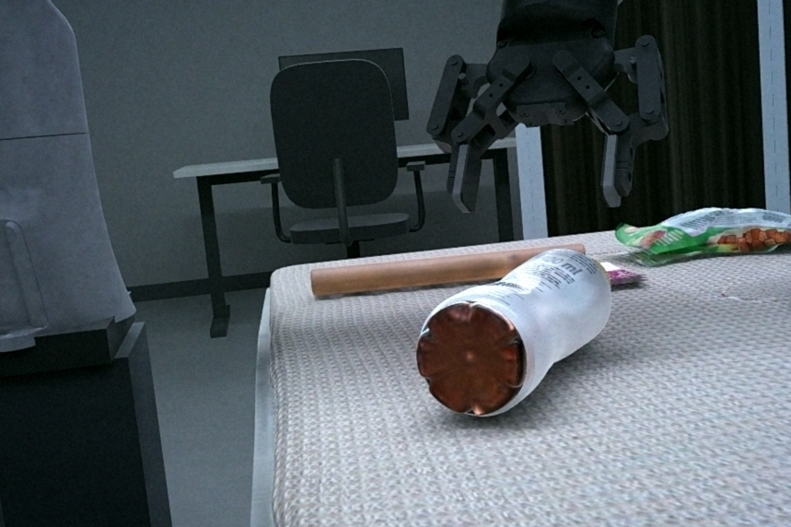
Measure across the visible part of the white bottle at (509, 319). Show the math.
True span: about 5.3 cm
Endpoints: (492, 283), (540, 380)
Span in pixels = sqrt((540 - 492)^2 + (380 - 283)^2) = 108 px
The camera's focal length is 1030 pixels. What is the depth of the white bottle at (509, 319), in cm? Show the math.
Distance from the camera = focal length * true span / span in pixels = 1030 * 5.3 / 108 = 50.5 cm
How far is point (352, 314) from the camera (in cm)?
80.6
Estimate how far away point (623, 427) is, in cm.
47.0
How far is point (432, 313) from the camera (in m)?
0.497
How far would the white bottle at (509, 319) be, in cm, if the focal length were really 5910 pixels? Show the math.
Distance from the camera = focal length * true span / span in pixels = 5910 * 5.3 / 108 = 290.0 cm
